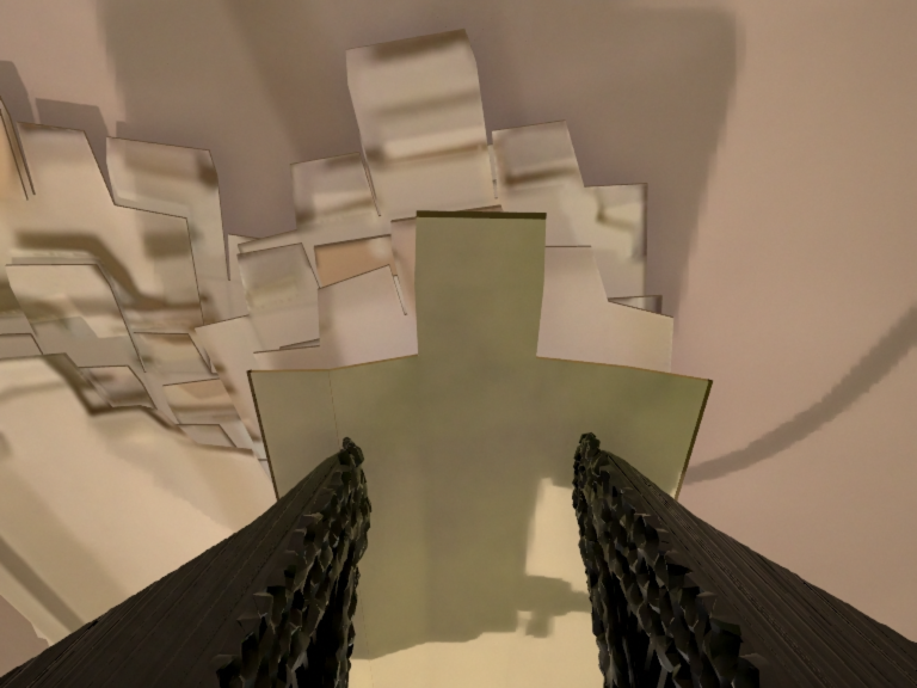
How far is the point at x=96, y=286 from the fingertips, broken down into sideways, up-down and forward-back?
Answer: 7.6 cm left, then 2.3 cm up, then 3.0 cm forward
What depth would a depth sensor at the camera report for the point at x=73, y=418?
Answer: Approx. 14.3 cm
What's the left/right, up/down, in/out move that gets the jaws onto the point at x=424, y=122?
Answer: 0.8 cm left, then 5.8 cm up, then 1.9 cm forward
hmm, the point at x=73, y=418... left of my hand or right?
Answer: Left
